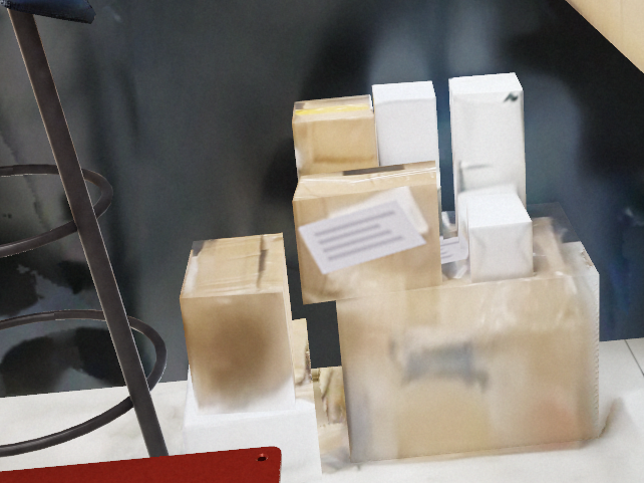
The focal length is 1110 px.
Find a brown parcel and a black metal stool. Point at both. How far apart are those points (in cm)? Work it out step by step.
Brown parcel: pixel (374, 224), depth ≈ 139.8 cm
Black metal stool: pixel (75, 194), depth ≈ 129.3 cm
Offset across the image ≈ 34.5 cm
Depth offset = 139.8 − 129.3 = 10.5 cm
Straight-line distance = √(offset across the image² + depth offset²) = √(34.5² + 10.5²) = 36.1 cm
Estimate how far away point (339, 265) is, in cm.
140.7
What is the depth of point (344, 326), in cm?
144.4
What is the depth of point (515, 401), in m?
1.51
